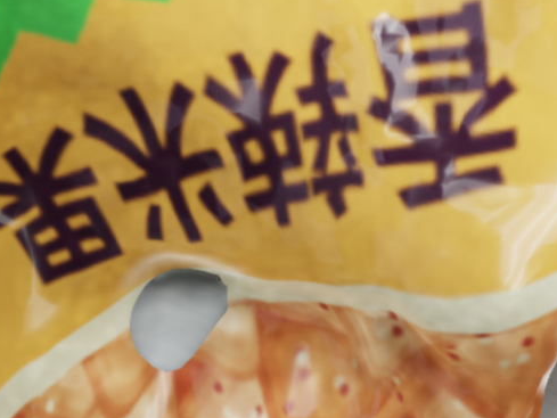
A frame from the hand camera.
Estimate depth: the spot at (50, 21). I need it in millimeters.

About 93mm.

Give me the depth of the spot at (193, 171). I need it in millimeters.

Its depth is about 104mm.

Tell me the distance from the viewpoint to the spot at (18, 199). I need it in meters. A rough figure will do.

Roughly 0.11m.

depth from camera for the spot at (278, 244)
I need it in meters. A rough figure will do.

Approximately 0.10m.

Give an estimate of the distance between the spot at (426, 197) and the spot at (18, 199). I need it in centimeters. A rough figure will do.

I'd say 5cm.

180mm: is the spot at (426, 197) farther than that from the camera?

No

